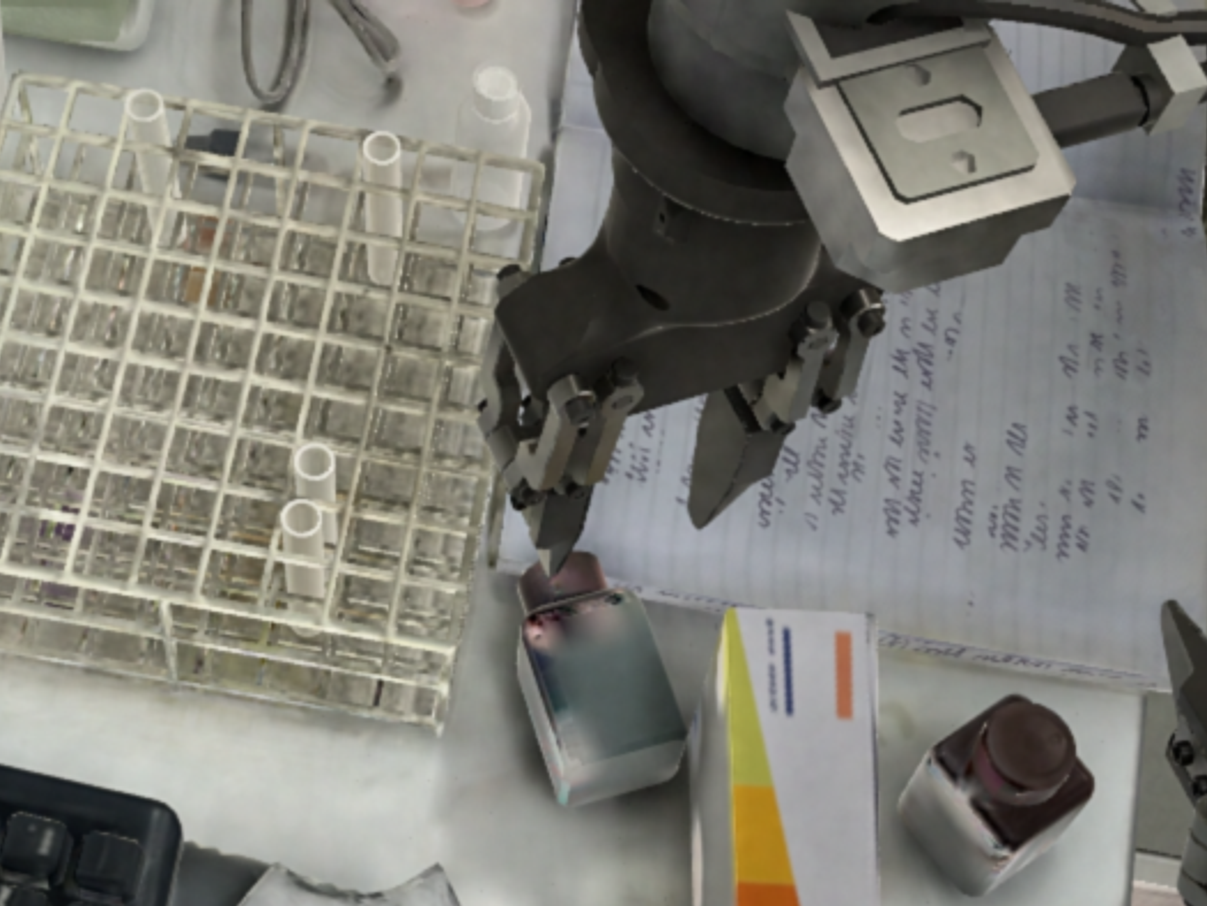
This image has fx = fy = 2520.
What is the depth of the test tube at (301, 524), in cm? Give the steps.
Real size ≈ 1.7 cm
Endpoints: (299, 499), (304, 556)
Size in pixels = sqrt((304 - 299)^2 + (556 - 499)^2) = 57 px
Distance = focal length * real size / size in pixels = 2520 * 1.7 / 57 = 75.2 cm
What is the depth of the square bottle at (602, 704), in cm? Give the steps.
Real size ≈ 6.3 cm
Endpoints: (568, 598), (630, 790)
Size in pixels = sqrt((630 - 568)^2 + (790 - 598)^2) = 202 px
Distance = focal length * real size / size in pixels = 2520 * 6.3 / 202 = 78.6 cm
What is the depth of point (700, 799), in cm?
75.2
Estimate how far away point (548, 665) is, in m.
0.751
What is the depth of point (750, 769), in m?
0.676
